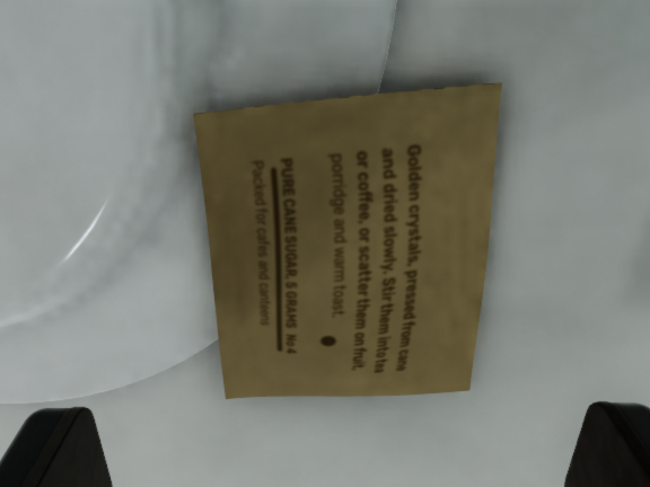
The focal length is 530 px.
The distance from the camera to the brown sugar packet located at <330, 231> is 0.086 m.
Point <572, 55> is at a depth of 0.079 m.
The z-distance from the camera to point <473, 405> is 0.112 m.
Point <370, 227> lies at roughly 0.085 m from the camera.
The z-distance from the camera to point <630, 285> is 0.096 m.
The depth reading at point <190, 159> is 0.084 m.
